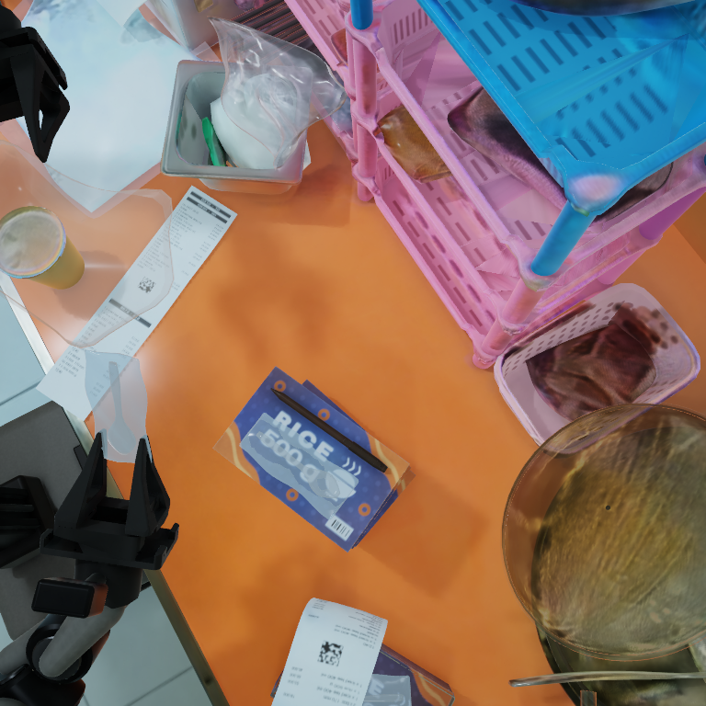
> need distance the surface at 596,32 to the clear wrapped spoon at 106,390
Somewhere around 46.2 centimeters.
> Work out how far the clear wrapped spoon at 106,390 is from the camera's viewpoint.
Its depth is about 54.5 centimeters.
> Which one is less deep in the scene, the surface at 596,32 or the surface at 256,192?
The surface at 596,32.
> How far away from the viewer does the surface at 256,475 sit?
It's roughly 69.3 centimeters from the lens.
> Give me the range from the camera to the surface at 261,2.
About 94.9 centimeters.
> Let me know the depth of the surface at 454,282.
Estimated at 89.4 centimeters.
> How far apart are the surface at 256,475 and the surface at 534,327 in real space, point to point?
Approximately 37.1 centimeters.
